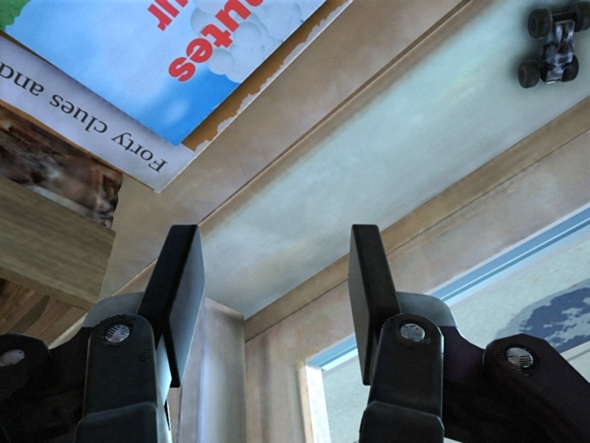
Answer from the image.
1. For the point at (176,252) and the point at (400,376), how much farther from the camera is the first in meters? Leave out the unit.
0.036
2. For the point at (124,217) and the point at (558,427), how much farther from the camera is the first in meters? Leave out the unit.
0.318
3. For the point at (166,39) and the point at (142,378), how much farther from the camera is the first in meters? Leave out the unit.
0.151
4. camera to the point at (85,276) distance pls
[meters] Leave out the unit.
0.268
